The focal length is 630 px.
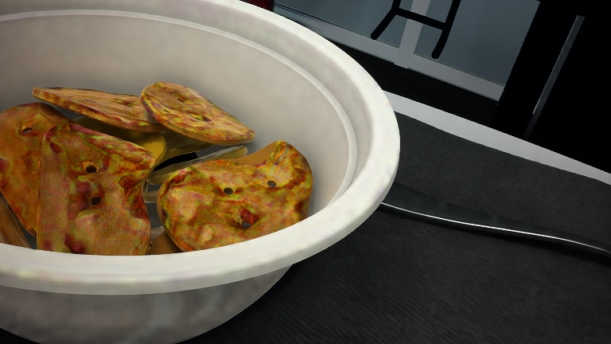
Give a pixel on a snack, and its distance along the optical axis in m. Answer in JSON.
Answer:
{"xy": [121, 198], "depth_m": 0.173}

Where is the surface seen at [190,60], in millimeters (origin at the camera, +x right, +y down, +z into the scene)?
(-43, -42, 238)

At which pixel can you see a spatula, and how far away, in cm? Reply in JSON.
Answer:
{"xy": [443, 213], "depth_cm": 25.0}

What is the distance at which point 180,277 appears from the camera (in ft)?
0.384

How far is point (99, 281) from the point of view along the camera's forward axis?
112mm

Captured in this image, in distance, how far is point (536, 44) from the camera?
1108mm

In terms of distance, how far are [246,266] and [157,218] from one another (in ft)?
0.336

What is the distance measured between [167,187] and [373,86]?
0.233ft

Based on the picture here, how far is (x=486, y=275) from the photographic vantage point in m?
0.232

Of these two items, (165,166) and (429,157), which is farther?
(429,157)

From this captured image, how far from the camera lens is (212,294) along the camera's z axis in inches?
5.78

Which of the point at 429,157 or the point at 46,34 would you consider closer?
the point at 46,34

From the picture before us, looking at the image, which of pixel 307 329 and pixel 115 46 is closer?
pixel 307 329

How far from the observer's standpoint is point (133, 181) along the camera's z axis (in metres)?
0.178

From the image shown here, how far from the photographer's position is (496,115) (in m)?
1.200

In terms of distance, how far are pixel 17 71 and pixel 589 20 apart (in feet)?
1.110

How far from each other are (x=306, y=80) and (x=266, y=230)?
0.065m

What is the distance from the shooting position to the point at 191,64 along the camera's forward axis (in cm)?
23.8

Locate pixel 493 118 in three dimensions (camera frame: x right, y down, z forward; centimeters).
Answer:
(36.0, -10.3, 120.4)
